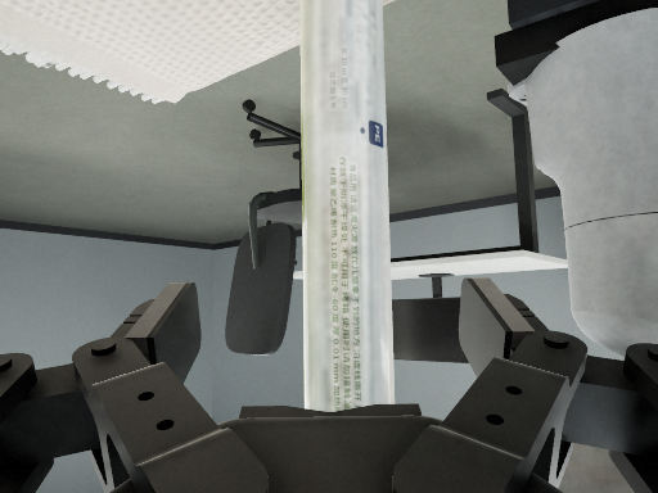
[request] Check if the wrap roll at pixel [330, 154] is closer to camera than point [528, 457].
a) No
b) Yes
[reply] a)
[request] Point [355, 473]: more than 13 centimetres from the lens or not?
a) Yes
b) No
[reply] b)
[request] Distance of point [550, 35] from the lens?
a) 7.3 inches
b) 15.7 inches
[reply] b)
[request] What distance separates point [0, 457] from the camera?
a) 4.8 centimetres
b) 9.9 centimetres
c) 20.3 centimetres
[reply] b)
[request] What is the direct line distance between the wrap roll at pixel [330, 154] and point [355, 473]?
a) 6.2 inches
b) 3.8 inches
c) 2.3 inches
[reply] a)
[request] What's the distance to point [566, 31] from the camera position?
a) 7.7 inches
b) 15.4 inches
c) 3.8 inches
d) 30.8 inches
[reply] b)
